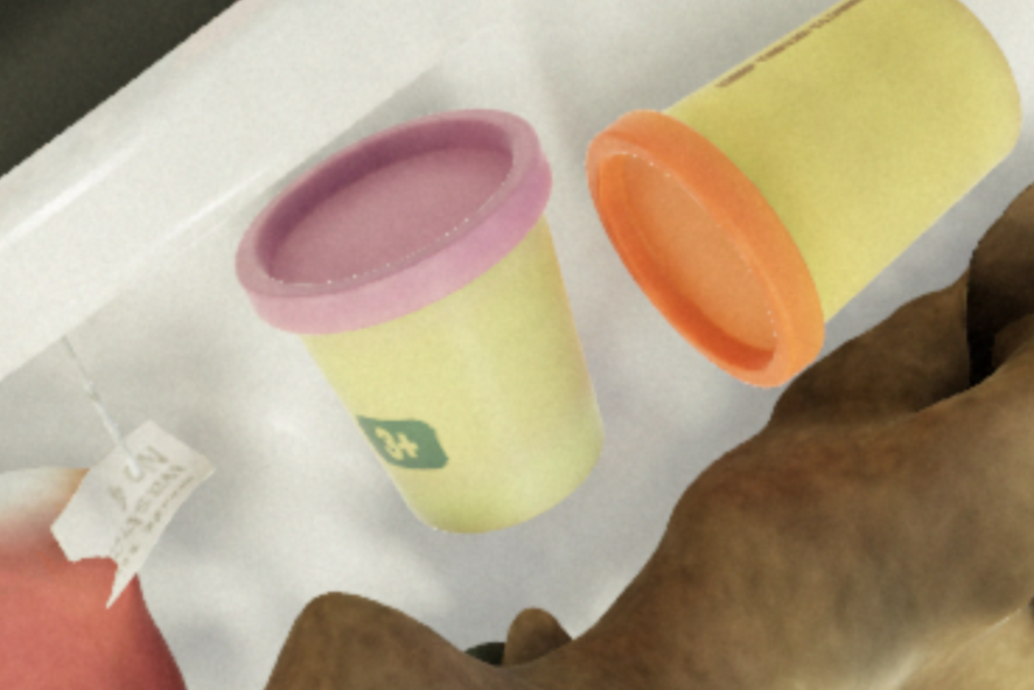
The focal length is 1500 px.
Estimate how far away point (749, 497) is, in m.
0.255
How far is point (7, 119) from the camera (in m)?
0.247
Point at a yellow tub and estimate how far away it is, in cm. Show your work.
Pixel: (903, 107)
Endpoints: (793, 28), (938, 217)
Apparent size = √((938 − 793)² + (217 − 28)²) = 238 px
Physical size ≈ 3.9 cm
Distance from the camera = focal length × physical size ÷ apparent size = 1500 × 3.9 ÷ 238 = 24.6 cm
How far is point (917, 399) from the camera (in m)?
0.271
